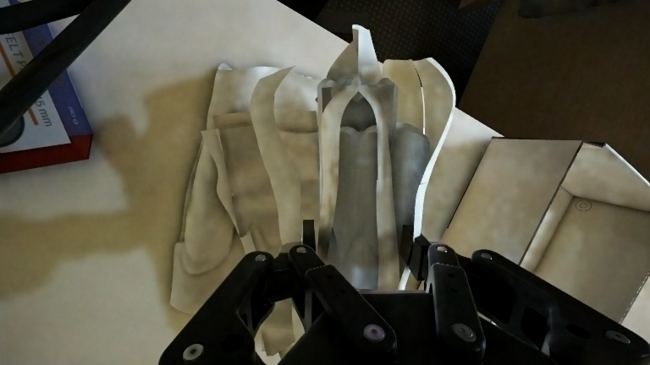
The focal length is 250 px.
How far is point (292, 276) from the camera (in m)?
0.12
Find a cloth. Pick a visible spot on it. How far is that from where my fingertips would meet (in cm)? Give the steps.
Where the fingertips would meet: pixel (354, 231), depth ≈ 17.2 cm
Cloth: pixel (388, 173), depth ≈ 14.5 cm
Ahead = object depth - fingertip depth = 14.5 - 17.2 = -2.7 cm
Right of the fingertips ≈ 1.7 cm
Down from the fingertips ≈ -3.9 cm
Total distance = √(ahead² + right² + down²) = √((-2.7)² + 1.7² + (-3.9)²) = 5.0 cm
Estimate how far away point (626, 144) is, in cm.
64.7
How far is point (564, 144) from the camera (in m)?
0.30
